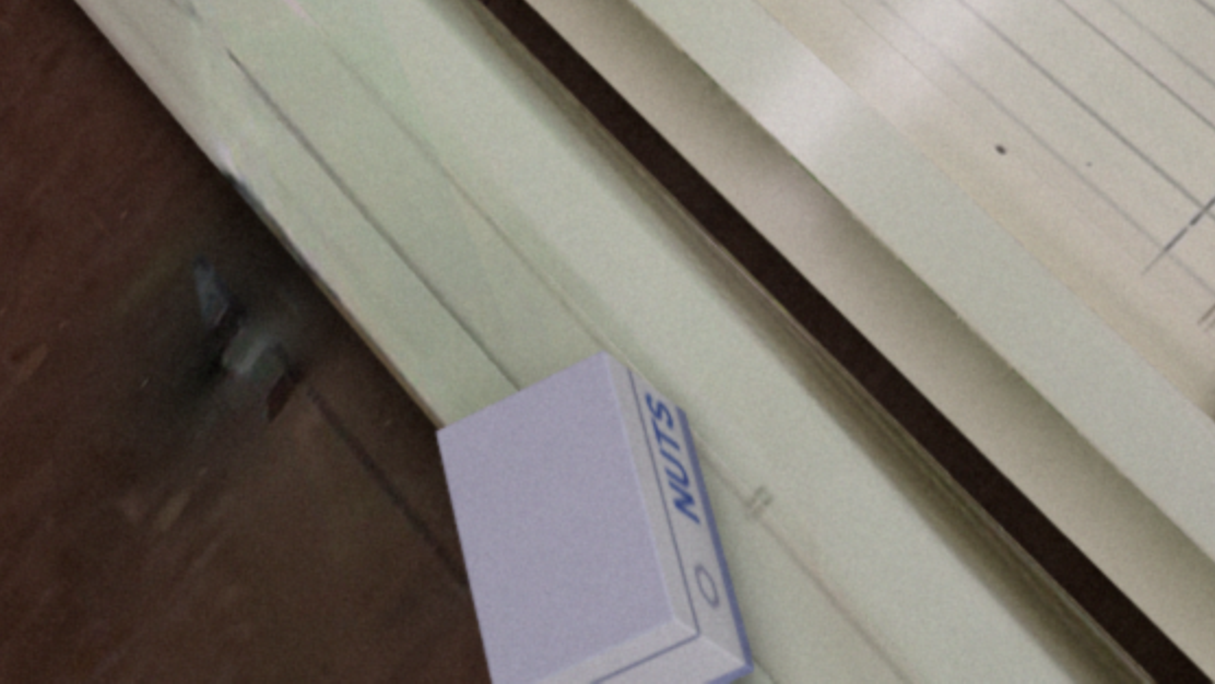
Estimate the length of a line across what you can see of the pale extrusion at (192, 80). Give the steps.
Physical span: about 4.0 cm
Endpoints: (164, 105), (222, 54)
Span in pixels = sqrt((222 - 164)^2 + (105 - 54)^2) = 77 px
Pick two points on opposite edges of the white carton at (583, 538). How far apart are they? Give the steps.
Physical span: about 10.9 cm
Endpoints: (467, 570), (709, 504)
Span in pixels = sqrt((709 - 467)^2 + (570 - 504)^2) = 251 px
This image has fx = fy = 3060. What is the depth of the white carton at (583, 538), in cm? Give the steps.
Depth = focal length * physical span / span in pixels = 3060 * 10.9 / 251 = 132.9 cm
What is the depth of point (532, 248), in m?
1.406
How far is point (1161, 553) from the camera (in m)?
1.205
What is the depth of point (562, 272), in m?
1.393
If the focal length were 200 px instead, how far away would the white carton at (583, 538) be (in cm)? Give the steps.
Depth = focal length * physical span / span in pixels = 200 * 10.9 / 251 = 8.7 cm
